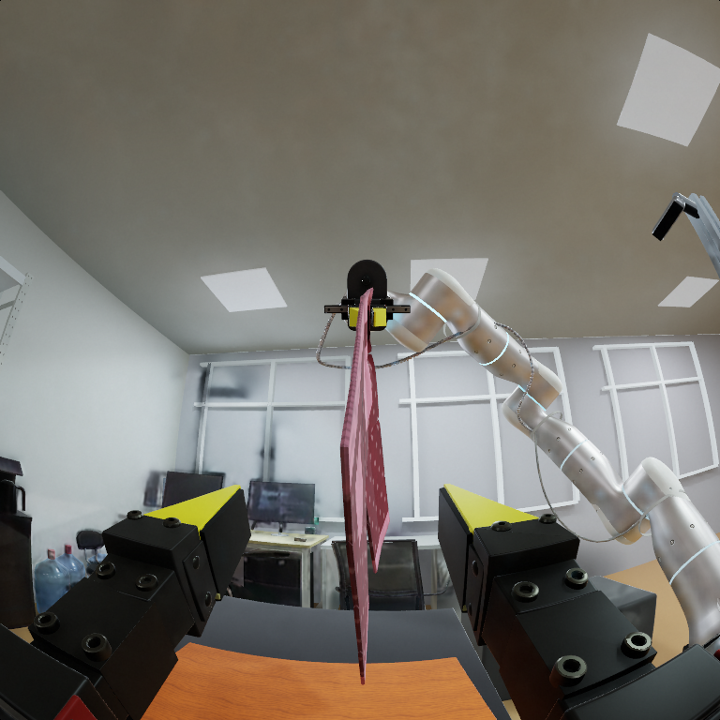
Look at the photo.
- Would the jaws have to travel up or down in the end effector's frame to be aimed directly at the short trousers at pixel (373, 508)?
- Down
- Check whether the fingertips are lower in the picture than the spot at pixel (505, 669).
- No
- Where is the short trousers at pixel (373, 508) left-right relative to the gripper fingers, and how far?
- Right by 2.3 centimeters
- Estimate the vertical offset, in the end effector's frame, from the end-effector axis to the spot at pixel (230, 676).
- Down by 35.0 centimeters
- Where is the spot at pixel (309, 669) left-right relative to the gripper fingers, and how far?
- Left by 6.1 centimeters
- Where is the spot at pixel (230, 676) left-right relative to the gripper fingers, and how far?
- Left by 15.6 centimeters
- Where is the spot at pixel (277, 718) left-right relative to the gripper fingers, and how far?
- Left by 7.8 centimeters
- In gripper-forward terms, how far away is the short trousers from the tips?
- 30.5 centimeters
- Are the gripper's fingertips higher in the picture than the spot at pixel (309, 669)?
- Yes
